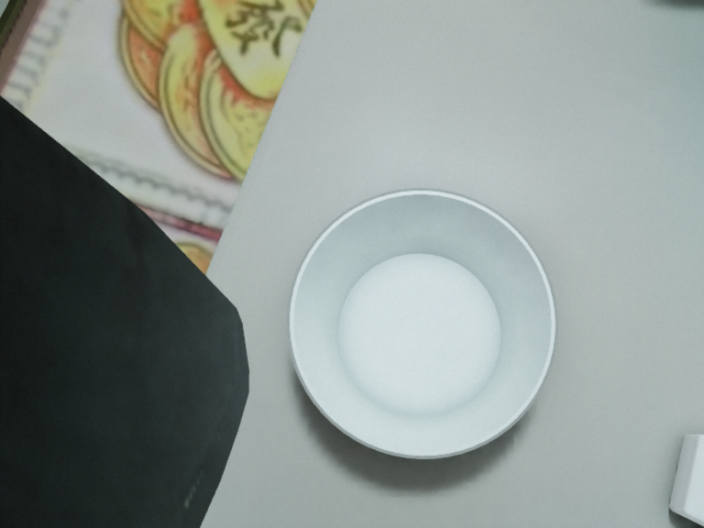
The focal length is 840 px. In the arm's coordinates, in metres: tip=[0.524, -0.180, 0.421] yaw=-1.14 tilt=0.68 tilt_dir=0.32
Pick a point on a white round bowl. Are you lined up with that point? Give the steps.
White round bowl: at (404, 360)
Spot straight below the gripper: (418, 406)
Error right in the image ≈ -0.007 m
Error up in the image ≈ 0.023 m
Image right, in the arm's axes = (cos(yaw), sin(yaw)) = (cos(-1.14), sin(-1.14)) = (0.418, -0.909)
Image up, in the arm's axes = (-sin(yaw), cos(yaw)) = (0.909, 0.418)
Move = error right * image right + error up * image up = -0.007 * (0.418, -0.909) + 0.023 * (0.909, 0.418) = (0.018, 0.016) m
Target = tip + move = (0.524, -0.180) + (0.018, 0.016) = (0.542, -0.164) m
Length of the move = sqrt(0.018^2 + 0.016^2) = 0.024 m
Lined up (within 0.02 m)? 0.024 >= 0.02, so no
